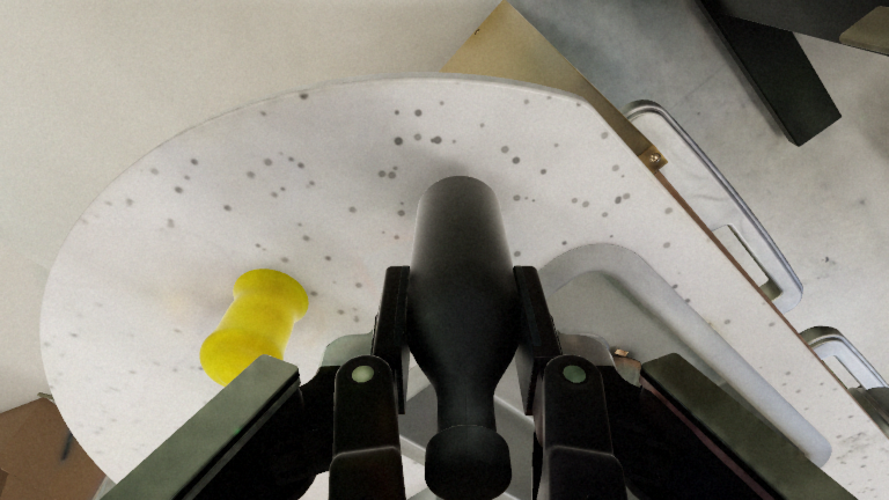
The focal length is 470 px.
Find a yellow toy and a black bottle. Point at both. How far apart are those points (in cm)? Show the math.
Yellow toy: pixel (262, 307), depth: about 19.6 cm
Black bottle: pixel (464, 347), depth: about 10.7 cm
Gap across the image: about 8.1 cm
Depth gap = 19.6 - 10.7 = 8.9 cm
Total distance = sqrt(gap across the image^2 + depth gap^2) = sqrt(8.1^2 + 8.9^2) = 12.0 cm
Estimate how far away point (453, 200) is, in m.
0.154
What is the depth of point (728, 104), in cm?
73.7
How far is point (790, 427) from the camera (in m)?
0.276
